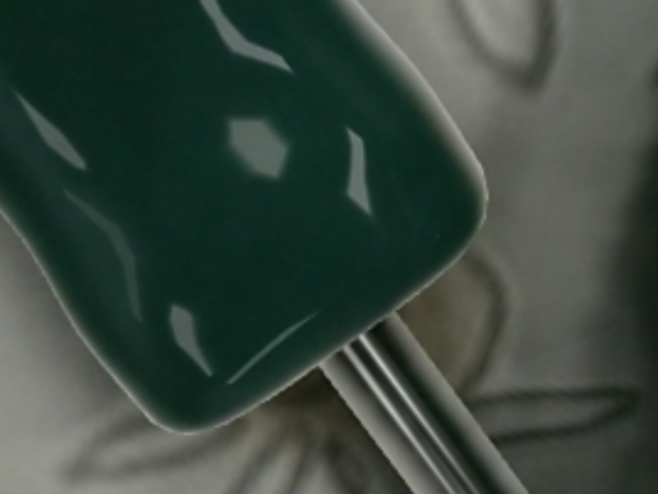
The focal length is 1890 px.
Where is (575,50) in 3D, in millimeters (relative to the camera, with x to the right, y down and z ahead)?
(14, -11, 107)

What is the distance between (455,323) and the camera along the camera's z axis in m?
0.11

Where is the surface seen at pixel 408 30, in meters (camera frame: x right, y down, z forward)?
(0.004, -0.012, 0.107)

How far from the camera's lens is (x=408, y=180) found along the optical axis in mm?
87

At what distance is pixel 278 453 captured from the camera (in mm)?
110

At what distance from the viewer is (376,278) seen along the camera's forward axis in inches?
3.44

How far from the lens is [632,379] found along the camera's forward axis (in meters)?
0.11

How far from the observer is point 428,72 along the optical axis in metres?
0.11

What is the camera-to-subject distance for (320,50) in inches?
3.42

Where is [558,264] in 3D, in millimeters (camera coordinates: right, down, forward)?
(13, 1, 108)

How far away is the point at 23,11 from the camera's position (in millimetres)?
85

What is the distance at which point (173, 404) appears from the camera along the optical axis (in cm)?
8.9
